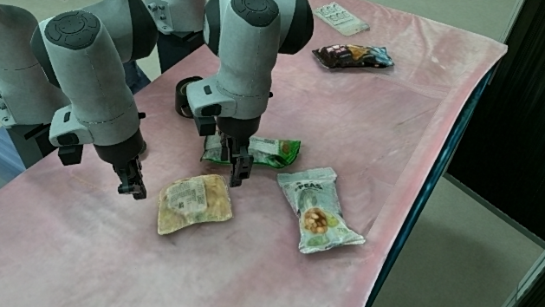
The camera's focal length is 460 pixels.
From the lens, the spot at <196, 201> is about 86.3 cm away.
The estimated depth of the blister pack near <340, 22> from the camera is 138.9 cm.
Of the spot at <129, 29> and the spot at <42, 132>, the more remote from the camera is the spot at <42, 132>.
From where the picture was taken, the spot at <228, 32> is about 64.9 cm away.
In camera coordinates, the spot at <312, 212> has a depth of 85.2 cm.
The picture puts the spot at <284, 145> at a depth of 98.5 cm.
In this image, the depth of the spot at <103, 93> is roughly 61.8 cm.
